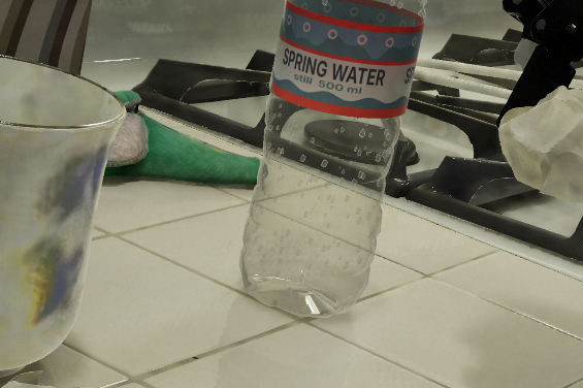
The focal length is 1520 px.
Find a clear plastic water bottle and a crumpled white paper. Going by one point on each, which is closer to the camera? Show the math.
Clear plastic water bottle: at (337, 215), depth ≈ 65.5 cm
Crumpled white paper: at (565, 168), depth ≈ 56.4 cm
Comparison: 56.4 < 65.5
Closer: crumpled white paper
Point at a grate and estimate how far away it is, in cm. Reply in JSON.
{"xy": [162, 95], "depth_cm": 102.3}
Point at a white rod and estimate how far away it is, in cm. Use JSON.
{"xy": [445, 81], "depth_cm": 112.1}
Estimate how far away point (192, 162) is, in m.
0.82
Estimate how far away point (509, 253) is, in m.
0.83
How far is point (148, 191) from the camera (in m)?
0.79
